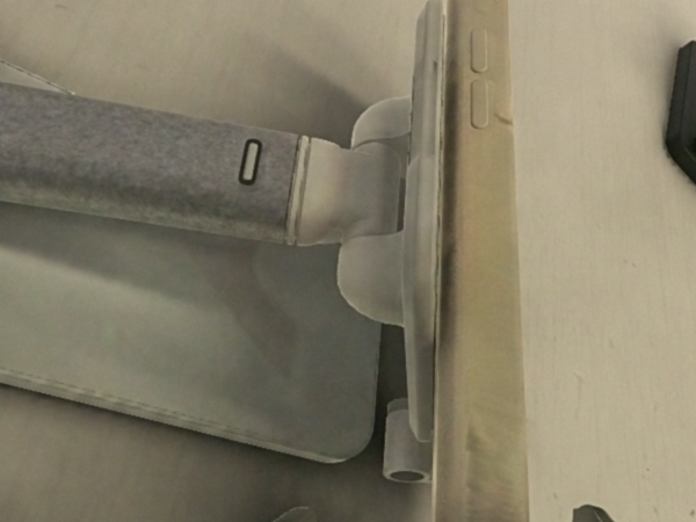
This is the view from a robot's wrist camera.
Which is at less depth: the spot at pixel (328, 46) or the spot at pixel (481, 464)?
The spot at pixel (481, 464).
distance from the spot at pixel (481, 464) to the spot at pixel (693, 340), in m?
Approximately 0.235 m.
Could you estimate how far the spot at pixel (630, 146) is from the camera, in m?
Approximately 0.327 m.
